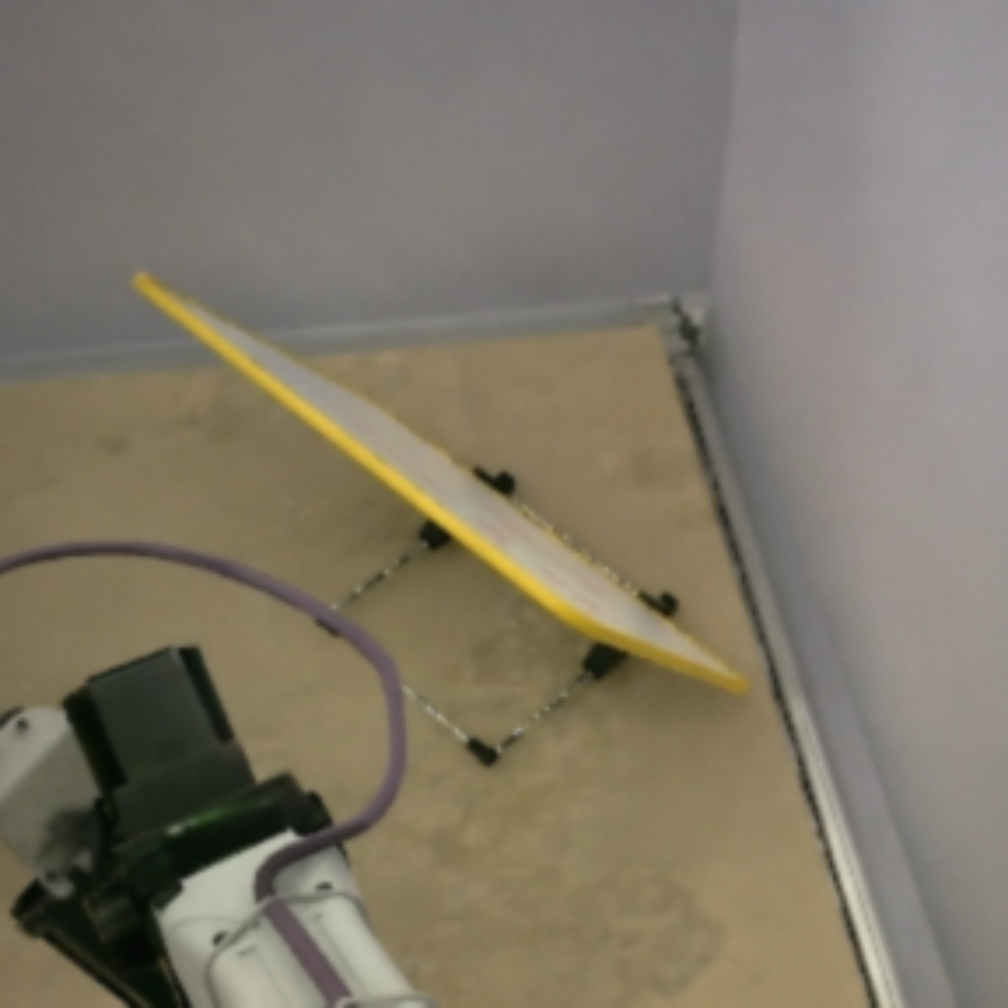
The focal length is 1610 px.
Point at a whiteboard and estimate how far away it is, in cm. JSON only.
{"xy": [596, 624], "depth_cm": 76.1}
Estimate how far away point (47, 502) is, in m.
1.078
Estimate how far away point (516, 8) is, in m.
1.076
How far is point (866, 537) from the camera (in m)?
0.983
